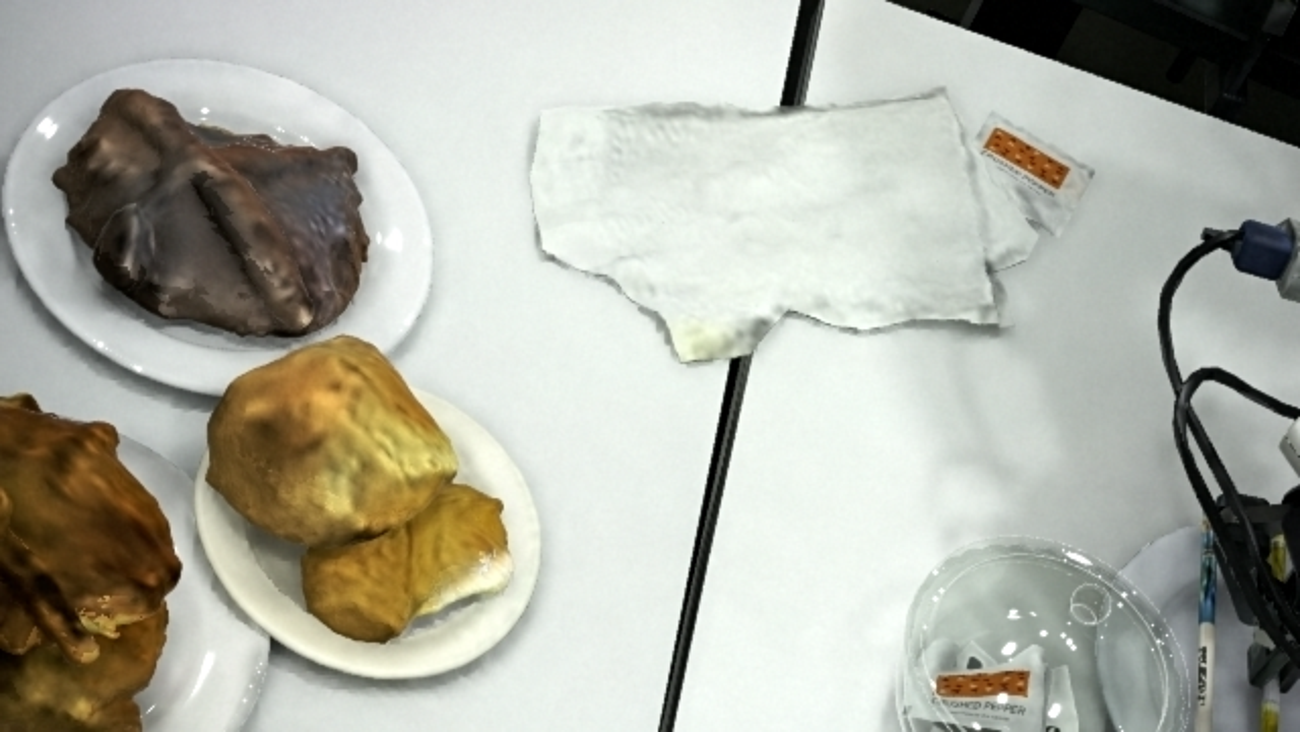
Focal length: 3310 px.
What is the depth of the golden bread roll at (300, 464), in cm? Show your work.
Physical span ≈ 8.6 cm
Endpoints: (237, 513), (407, 384)
Span in pixels = sqrt((407 - 237)^2 + (513 - 384)^2) = 213 px
Distance from the camera = focal length * physical span / span in pixels = 3310 * 8.6 / 213 = 133.6 cm
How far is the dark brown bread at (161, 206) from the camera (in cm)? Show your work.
Physical span ≈ 13.8 cm
Endpoints: (53, 176), (361, 262)
Span in pixels = sqrt((361 - 53)^2 + (262 - 176)^2) = 320 px
Distance from the camera = focal length * physical span / span in pixels = 3310 * 13.8 / 320 = 142.7 cm
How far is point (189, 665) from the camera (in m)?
1.31
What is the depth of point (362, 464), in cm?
132.5
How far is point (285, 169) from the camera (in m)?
1.44
